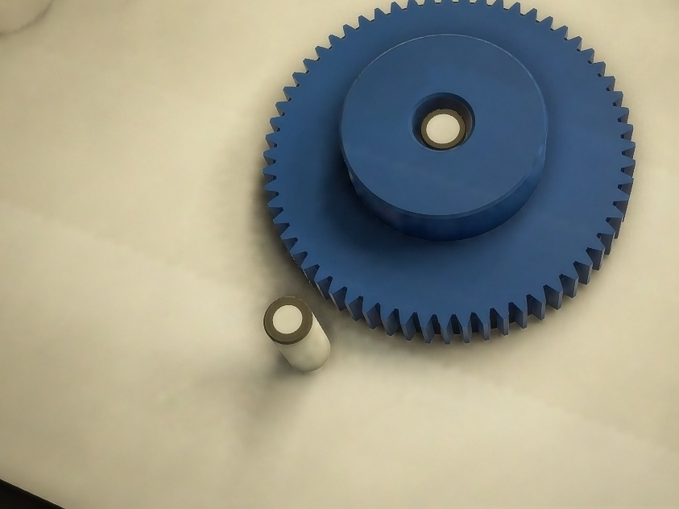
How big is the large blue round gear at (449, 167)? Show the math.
True size ~ 6.3 cm
Endpoints: (269, 122), (625, 211)
Size in the image = sqrt((625 - 269)**2 + (211 - 122)**2) = 367 px
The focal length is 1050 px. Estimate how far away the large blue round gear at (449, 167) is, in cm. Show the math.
Distance from the camera = focal length * true size / size in the image = 1050 * 6.3 / 367 = 18.0 cm
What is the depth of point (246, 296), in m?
0.182
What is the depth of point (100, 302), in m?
0.185
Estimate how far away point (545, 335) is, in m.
0.173
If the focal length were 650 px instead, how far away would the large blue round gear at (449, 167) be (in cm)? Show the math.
Distance from the camera = focal length * true size / size in the image = 650 * 6.3 / 367 = 11.2 cm
